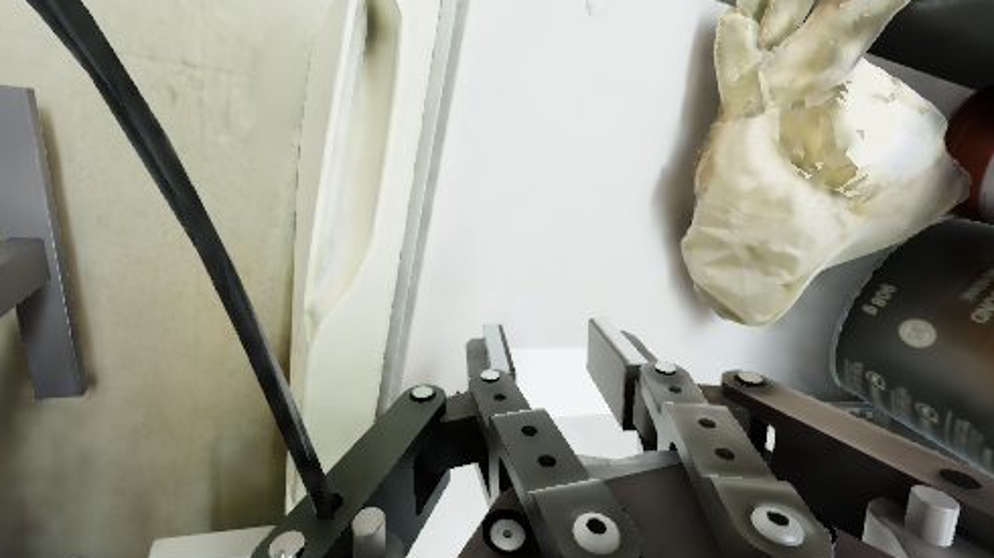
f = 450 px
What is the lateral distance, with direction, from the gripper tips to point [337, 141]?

0.09 metres left

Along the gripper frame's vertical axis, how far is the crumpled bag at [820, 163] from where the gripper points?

0.06 metres up

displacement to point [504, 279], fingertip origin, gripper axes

0.01 metres left, 0.00 metres up, 0.07 metres forward

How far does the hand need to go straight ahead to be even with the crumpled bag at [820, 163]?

0.04 metres

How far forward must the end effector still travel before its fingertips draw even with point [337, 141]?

0.06 metres

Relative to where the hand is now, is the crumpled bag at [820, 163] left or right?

right

